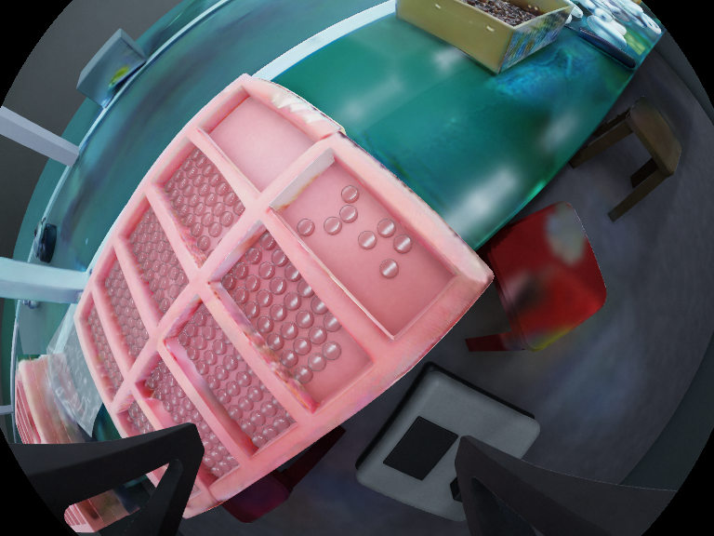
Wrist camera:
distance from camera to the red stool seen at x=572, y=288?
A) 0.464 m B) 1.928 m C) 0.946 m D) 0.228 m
A) 0.464 m
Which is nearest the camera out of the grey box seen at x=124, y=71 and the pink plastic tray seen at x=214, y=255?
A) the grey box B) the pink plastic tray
B) the pink plastic tray
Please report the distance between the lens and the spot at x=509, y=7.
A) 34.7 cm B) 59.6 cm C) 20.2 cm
C) 20.2 cm
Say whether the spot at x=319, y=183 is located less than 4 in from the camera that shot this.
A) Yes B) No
B) No
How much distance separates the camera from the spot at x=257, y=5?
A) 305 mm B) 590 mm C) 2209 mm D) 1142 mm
A) 305 mm
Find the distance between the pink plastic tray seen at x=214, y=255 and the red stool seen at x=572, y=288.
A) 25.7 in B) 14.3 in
A) 25.7 in
